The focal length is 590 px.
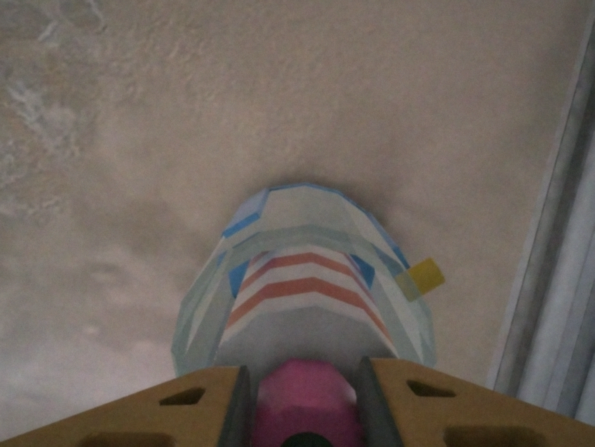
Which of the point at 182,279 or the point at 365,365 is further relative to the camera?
the point at 182,279

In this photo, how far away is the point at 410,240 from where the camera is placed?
188 millimetres

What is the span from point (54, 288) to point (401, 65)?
0.425ft

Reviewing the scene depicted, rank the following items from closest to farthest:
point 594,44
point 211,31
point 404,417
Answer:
point 404,417 → point 211,31 → point 594,44

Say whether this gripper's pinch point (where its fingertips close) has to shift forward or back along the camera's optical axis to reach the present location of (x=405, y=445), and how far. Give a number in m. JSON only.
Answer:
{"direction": "back", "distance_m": 0.030}

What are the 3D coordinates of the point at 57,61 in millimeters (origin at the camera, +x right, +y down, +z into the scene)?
(-72, -49, 179)

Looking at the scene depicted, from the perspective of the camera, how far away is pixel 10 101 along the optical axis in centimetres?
18.1

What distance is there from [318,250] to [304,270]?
21mm

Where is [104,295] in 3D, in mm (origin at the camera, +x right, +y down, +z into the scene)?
(-62, 23, 191)

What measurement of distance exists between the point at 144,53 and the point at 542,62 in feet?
0.394

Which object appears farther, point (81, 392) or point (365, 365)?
point (81, 392)

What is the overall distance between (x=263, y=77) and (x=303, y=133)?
0.021 metres

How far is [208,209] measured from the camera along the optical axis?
0.612 feet

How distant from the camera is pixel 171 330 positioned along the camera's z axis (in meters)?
0.193

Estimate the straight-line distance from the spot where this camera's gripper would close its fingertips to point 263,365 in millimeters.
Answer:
8

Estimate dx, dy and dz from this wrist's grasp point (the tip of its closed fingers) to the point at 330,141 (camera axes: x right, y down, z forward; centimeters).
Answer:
(0.9, -5.0, 9.4)

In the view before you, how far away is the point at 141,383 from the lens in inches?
7.73

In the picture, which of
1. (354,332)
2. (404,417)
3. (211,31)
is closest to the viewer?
(404,417)

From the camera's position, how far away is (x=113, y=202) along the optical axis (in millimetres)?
186

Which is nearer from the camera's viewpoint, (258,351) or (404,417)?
(404,417)

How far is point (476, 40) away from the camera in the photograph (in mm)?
178

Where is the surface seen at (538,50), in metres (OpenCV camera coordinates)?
(0.073, -0.052, 0.179)

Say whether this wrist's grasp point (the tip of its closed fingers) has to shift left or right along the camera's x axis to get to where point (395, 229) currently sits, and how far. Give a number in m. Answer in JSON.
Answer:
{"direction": "right", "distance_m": 0.030}

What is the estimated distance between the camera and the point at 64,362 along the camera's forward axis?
0.640ft

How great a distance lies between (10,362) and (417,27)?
16.8 cm

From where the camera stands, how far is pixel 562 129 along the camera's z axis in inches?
7.62
